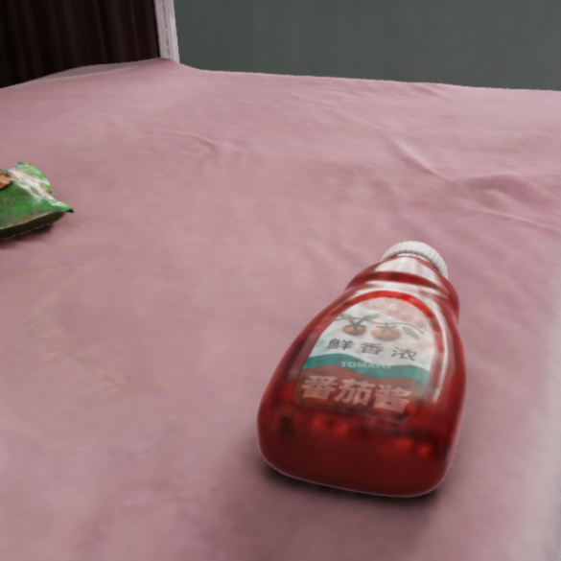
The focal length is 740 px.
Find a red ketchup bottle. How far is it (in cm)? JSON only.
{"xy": [344, 408], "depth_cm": 27.3}
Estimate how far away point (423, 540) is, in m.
0.261
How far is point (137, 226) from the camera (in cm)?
52.4
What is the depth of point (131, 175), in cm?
62.3
